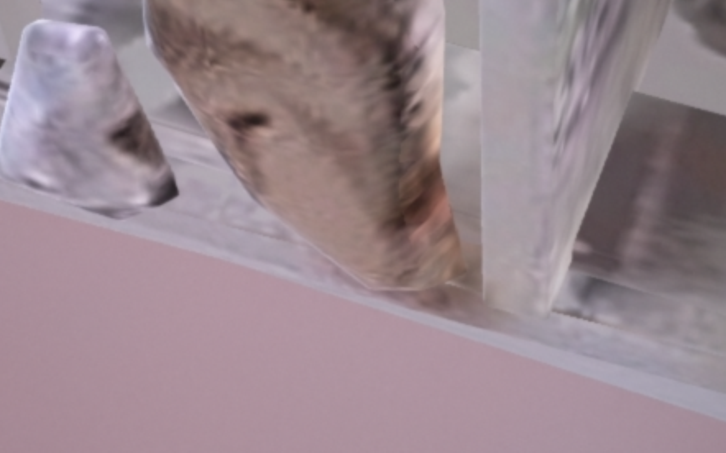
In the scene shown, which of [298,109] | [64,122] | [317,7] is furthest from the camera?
[64,122]

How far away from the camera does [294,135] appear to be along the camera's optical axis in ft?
1.58

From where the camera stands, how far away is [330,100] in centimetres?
46.4

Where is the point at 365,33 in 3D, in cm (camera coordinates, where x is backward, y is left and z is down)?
(-44.3, -0.1, -4.6)

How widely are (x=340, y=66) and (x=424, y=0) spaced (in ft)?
0.09

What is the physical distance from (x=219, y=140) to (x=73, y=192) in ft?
0.18

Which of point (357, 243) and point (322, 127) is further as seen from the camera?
point (357, 243)

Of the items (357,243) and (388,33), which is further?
(357,243)

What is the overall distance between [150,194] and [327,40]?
10.4 centimetres

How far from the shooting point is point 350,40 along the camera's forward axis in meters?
0.44

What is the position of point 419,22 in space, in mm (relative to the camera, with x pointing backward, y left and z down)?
(-447, -14, -49)

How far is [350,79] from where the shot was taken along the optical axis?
456 millimetres

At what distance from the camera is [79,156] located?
0.52 meters

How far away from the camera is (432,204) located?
512 mm

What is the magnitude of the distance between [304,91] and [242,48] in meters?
0.02

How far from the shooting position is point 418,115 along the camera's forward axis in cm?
47.7

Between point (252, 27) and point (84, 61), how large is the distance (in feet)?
0.20

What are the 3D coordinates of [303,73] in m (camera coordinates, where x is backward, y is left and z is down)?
(-0.457, 0.015, -0.038)

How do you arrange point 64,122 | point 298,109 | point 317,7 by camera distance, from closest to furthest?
1. point 317,7
2. point 298,109
3. point 64,122

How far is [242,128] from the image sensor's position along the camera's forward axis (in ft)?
1.60

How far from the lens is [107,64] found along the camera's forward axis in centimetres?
49.3

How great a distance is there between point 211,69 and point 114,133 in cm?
5.0
